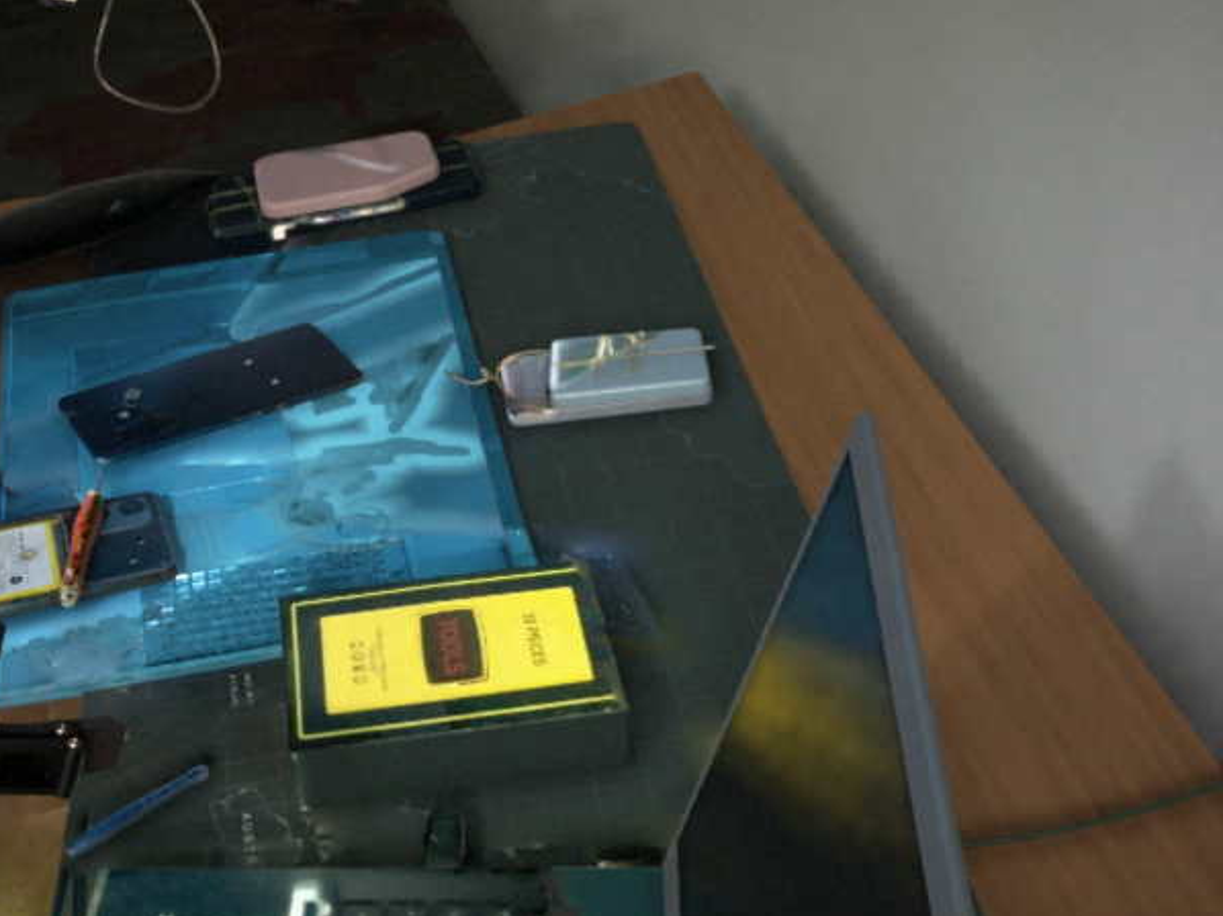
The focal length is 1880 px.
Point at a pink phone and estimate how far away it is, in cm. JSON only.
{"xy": [367, 174], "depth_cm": 127.6}
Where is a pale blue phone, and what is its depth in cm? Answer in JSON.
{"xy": [624, 360], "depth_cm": 107.4}
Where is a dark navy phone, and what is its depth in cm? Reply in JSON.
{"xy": [195, 385], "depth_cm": 111.5}
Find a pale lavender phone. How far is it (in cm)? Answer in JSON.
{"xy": [530, 393], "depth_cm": 107.3}
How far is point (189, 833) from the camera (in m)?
0.837
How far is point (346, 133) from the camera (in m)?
2.212
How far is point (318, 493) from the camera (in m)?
1.028
